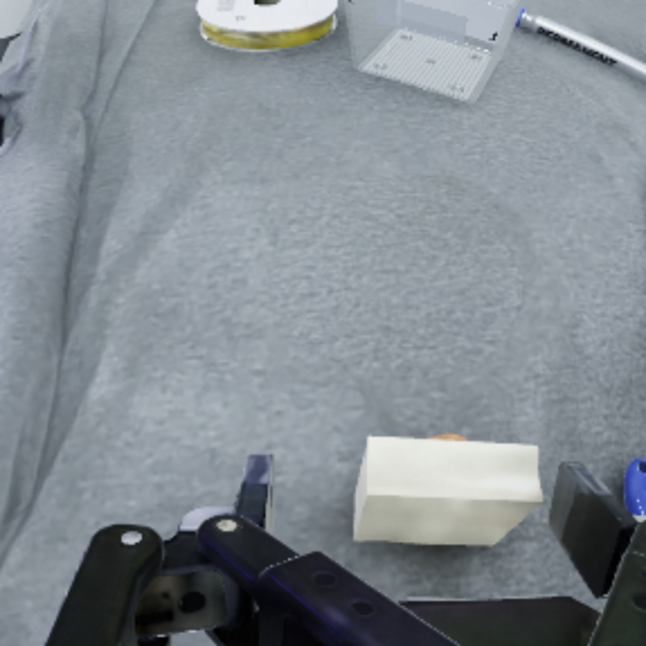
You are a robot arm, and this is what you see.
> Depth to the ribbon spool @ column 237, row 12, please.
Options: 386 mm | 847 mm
386 mm
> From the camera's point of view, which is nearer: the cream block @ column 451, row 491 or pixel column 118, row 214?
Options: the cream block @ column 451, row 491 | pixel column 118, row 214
the cream block @ column 451, row 491
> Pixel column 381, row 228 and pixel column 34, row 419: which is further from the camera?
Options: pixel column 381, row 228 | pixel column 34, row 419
pixel column 381, row 228
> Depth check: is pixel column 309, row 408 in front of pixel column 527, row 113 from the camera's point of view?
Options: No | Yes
Yes
